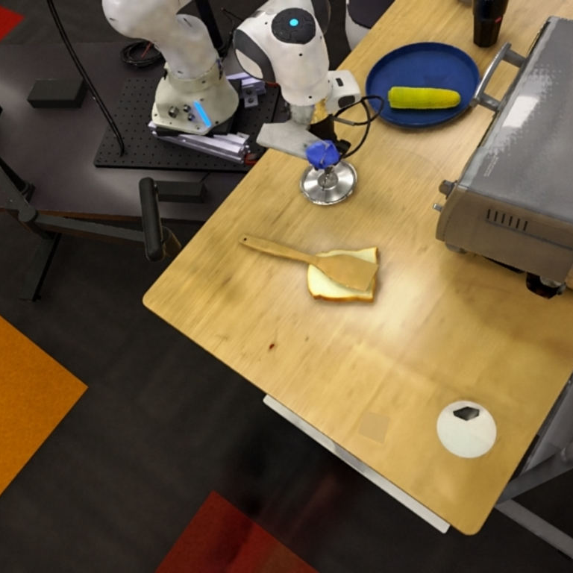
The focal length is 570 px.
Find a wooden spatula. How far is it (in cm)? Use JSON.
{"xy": [356, 274], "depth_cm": 106.6}
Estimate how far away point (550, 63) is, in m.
0.924
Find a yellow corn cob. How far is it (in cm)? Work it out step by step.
Pixel: (425, 99)
Opposite edges: (387, 97), (460, 99)
Apparent size = √((460 - 387)² + (99 - 97)²) = 73 px
Real size ≈ 15.1 cm
Distance from the camera = focal length × real size / apparent size = 570 × 15.1 / 73 = 117.9 cm
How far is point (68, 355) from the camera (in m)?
2.120
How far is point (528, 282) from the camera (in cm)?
102.3
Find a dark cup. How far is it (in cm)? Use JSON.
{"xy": [485, 27], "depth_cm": 123.7}
